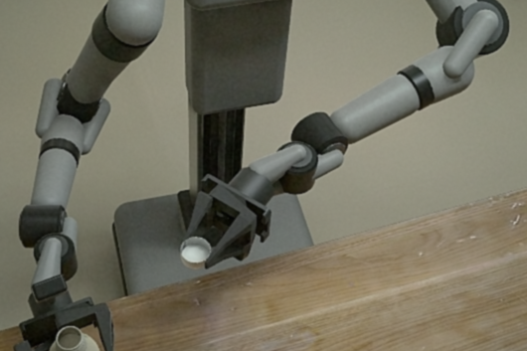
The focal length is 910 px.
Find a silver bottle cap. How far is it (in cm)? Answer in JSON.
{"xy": [196, 250], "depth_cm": 116.7}
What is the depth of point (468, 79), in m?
1.289
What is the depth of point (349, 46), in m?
2.920
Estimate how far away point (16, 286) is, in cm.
236.3
